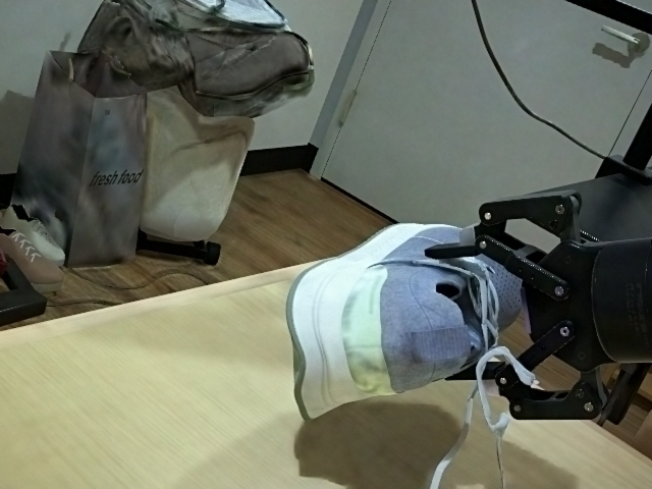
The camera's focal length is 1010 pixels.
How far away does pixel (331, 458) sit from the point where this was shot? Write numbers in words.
Sixty-eight centimetres
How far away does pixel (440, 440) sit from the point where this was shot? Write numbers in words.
Seventy-five centimetres
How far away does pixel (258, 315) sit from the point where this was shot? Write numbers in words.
Eighty-two centimetres
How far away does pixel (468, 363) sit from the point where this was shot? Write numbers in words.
Sixty-eight centimetres
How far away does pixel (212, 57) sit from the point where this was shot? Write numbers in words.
Two hundred thirty-three centimetres
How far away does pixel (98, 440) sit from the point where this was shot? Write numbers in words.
Sixty centimetres
